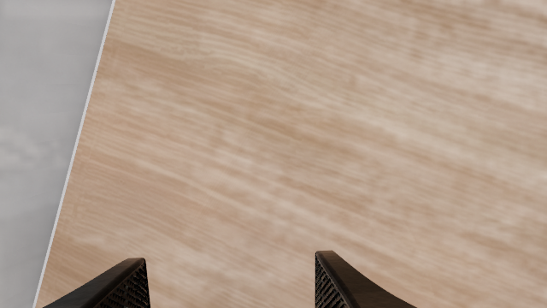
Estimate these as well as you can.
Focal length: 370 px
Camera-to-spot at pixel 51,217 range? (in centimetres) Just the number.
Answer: 28.0
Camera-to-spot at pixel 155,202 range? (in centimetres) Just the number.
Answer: 26.0
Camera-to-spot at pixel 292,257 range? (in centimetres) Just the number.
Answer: 23.6
